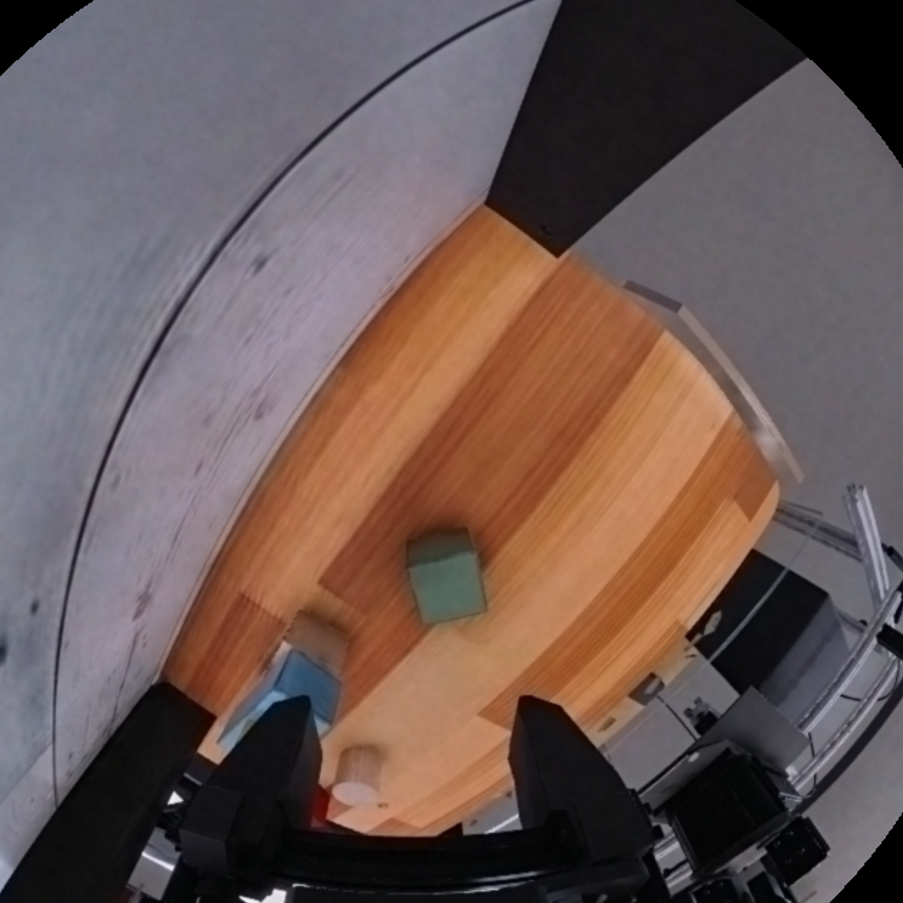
(1) From this vantage point, how far off is the cylinder at (353, 761)?
[1] 1.7 inches [2] 8.0 inches [3] 2.9 inches [4] 4.8 inches
Solution: [2] 8.0 inches
(2) Tell me how wide the green cube at (453, 595) is.
[1] 1.1 inches [2] 2.2 inches
Solution: [1] 1.1 inches
(3) the depth at the green cube at (453, 595)?
[1] 12.1 inches [2] 6.2 inches [3] 23.6 inches [4] 3.2 inches
Solution: [2] 6.2 inches
(4) How far is the green cube at (453, 595) located from the cylinder at (353, 761)?
[1] 2.5 inches [2] 5.5 inches [3] 8.2 inches [4] 3.8 inches
Solution: [2] 5.5 inches
